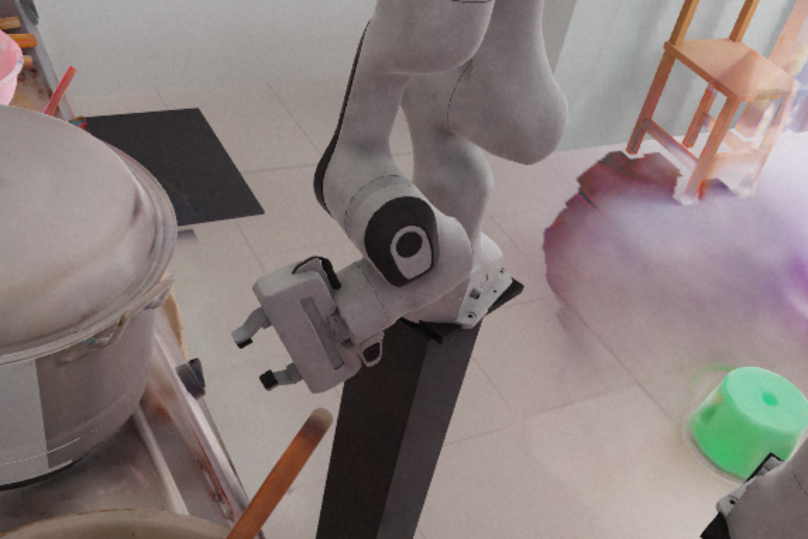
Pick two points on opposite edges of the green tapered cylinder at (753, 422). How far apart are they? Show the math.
Real size ≈ 29.5 cm
Opposite edges: (711, 469), (789, 382)
Size in pixels = √((789 − 711)² + (469 − 382)²) = 117 px
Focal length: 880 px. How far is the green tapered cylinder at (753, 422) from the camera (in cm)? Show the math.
Distance = focal length × real size / size in pixels = 880 × 29.5 / 117 = 221.9 cm
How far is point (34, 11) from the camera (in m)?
1.604
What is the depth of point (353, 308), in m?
1.018
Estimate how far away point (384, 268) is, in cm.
98.7
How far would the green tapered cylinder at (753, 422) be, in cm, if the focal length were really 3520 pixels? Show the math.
Distance = focal length × real size / size in pixels = 3520 × 29.5 / 117 = 887.5 cm
